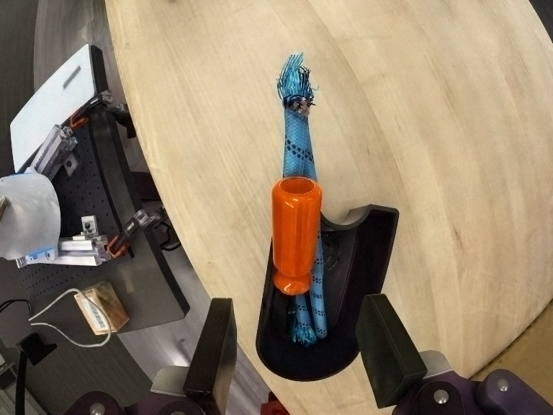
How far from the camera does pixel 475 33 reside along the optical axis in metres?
0.206

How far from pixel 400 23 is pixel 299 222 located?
278mm

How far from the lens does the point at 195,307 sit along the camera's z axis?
3.781ft

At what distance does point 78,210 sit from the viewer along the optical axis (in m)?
0.360

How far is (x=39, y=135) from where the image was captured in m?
0.347

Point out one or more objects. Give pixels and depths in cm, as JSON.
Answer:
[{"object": "orange screwdriver", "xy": [291, 207], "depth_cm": 12.9}, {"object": "blue rope", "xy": [294, 155], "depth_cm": 14.3}, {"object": "small carton", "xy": [103, 292], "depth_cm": 35.8}]

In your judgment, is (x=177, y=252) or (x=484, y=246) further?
(x=177, y=252)

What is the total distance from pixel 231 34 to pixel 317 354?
0.351 m

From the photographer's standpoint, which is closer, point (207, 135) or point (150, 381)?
point (207, 135)

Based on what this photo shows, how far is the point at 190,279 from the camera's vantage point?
44.72 inches

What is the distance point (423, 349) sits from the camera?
0.834 ft

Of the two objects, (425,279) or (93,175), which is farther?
(93,175)

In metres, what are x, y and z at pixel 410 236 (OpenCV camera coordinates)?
(0.144, 0.032, 0.237)

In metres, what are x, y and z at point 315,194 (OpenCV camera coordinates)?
(0.021, -0.007, 0.131)

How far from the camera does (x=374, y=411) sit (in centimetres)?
26.8

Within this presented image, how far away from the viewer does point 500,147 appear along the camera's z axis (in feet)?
0.735

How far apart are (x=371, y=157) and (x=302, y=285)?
14.3cm

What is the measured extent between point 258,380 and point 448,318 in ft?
4.395
